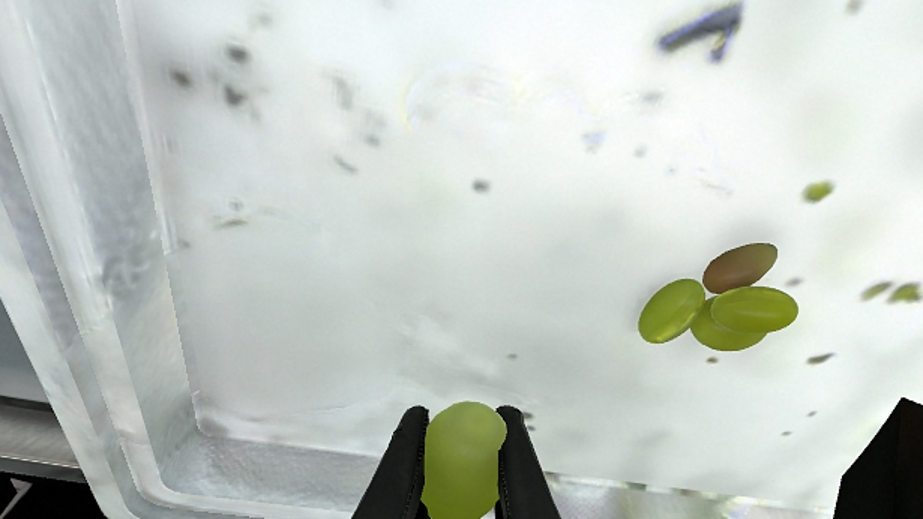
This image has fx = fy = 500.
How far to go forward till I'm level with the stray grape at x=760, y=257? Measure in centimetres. Around 6.5 centimetres.
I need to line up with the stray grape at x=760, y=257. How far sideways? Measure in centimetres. 9.6 centimetres right.
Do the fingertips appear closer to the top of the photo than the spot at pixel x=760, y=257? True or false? False.
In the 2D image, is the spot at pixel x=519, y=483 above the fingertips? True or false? False.
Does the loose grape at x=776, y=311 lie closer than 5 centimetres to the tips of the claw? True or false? False.
